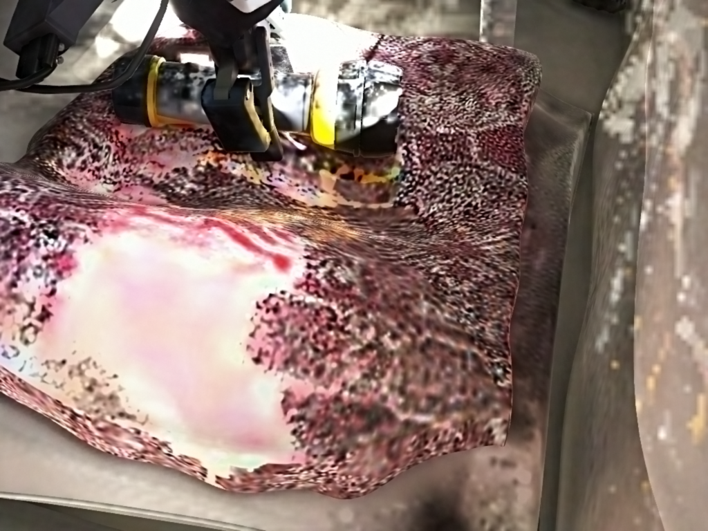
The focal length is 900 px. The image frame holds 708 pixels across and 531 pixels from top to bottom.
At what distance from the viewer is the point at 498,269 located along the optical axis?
0.549 meters

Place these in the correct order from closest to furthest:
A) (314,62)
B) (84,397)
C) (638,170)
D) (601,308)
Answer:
(84,397) < (601,308) < (638,170) < (314,62)

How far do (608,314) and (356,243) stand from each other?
0.542 feet

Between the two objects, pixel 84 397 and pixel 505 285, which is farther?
pixel 505 285

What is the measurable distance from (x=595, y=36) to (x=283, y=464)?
64.6cm

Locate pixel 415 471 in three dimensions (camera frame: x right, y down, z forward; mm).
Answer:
(33, 111, 484)

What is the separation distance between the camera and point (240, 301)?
47.1cm

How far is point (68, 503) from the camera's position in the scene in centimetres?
49.2

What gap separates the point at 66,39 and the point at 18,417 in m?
0.200

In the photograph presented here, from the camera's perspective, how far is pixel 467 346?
0.487 m

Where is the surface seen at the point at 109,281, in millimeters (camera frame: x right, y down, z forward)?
(-125, 8, 461)

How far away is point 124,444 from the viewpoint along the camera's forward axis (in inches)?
18.07

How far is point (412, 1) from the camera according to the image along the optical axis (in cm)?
90.9

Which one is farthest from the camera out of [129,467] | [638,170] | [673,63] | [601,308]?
[638,170]

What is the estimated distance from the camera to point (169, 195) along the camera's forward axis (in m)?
0.605

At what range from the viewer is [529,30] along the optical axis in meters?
0.909

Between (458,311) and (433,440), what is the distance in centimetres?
7.7

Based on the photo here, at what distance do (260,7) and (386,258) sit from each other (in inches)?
6.40

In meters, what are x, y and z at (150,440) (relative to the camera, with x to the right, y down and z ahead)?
(-0.104, 0.089, 0.457)

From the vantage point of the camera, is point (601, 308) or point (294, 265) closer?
point (294, 265)

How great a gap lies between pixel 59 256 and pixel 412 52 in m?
0.356

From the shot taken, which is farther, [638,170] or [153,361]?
[638,170]

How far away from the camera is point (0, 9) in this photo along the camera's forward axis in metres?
0.818
